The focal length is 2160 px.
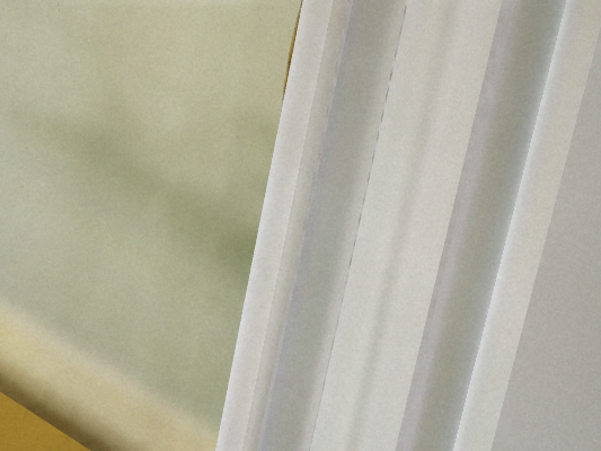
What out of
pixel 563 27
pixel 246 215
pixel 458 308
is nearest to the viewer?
pixel 563 27

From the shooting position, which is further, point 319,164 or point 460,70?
point 319,164

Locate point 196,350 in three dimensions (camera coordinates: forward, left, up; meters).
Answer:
(0.465, 0.022, -0.027)

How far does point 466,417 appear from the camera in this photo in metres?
0.34

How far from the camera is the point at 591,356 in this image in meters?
0.35

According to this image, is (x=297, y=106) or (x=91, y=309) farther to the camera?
(x=91, y=309)

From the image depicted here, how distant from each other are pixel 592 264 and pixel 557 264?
1.2 cm

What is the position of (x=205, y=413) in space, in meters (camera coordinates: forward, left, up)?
(0.468, 0.020, -0.041)

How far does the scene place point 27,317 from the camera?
497 millimetres

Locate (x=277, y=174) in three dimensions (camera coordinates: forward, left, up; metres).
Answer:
(0.351, 0.004, 0.008)

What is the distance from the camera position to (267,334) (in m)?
0.36

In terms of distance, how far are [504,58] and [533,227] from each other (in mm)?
26

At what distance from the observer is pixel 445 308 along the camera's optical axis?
1.119ft

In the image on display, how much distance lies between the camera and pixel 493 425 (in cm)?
33.7

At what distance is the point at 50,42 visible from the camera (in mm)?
470

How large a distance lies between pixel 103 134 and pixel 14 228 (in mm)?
40

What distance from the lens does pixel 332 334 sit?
1.161ft

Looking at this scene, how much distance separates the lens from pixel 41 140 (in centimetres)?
47.9

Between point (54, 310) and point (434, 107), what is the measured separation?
0.18 m

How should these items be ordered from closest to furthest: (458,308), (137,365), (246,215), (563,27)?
(563,27)
(458,308)
(246,215)
(137,365)

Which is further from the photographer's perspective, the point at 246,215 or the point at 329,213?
the point at 246,215

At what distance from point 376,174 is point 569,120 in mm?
39

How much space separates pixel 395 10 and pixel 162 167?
13.7 centimetres
